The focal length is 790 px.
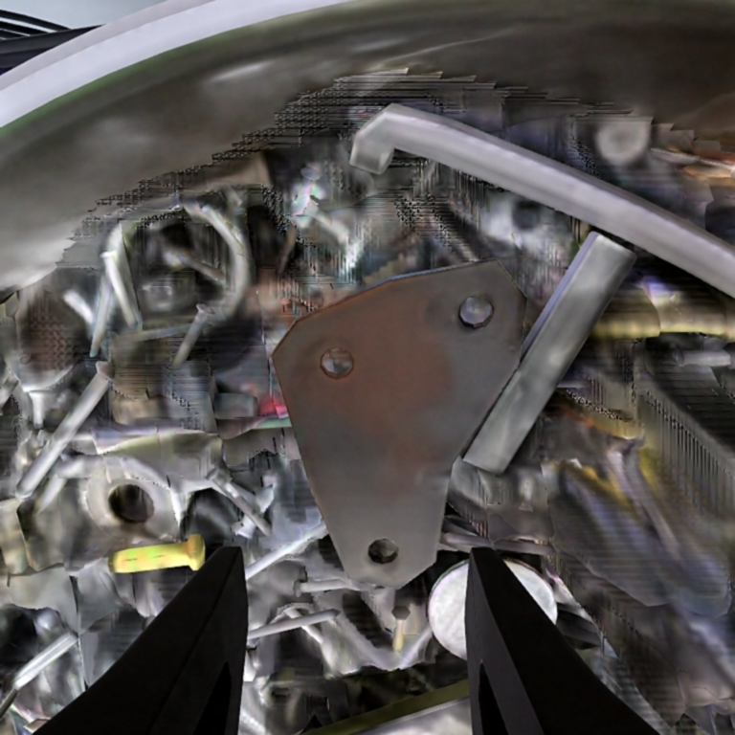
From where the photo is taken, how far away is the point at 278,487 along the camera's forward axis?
0.129m

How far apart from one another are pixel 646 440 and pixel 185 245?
0.270 feet

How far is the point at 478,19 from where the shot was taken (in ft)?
0.293

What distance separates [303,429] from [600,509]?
44mm

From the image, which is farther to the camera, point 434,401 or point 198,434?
point 198,434

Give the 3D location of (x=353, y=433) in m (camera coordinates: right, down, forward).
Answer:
(-0.002, 0.009, 0.108)

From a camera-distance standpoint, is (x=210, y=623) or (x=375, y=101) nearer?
(x=210, y=623)

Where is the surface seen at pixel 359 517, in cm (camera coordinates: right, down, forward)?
(-0.1, 2.1, 11.3)

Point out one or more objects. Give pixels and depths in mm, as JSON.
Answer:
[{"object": "rusty grey metal plate", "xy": [391, 475], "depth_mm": 111}]

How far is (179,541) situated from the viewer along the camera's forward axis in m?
0.129

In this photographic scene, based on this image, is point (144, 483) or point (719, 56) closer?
point (719, 56)

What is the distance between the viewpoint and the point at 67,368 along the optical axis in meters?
0.128

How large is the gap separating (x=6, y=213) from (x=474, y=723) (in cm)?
8.9

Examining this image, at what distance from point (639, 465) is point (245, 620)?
2.49 inches

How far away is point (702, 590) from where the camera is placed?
9.8 centimetres

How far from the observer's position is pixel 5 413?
141mm

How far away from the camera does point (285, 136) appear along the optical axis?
11.6cm

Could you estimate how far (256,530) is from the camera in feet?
0.418
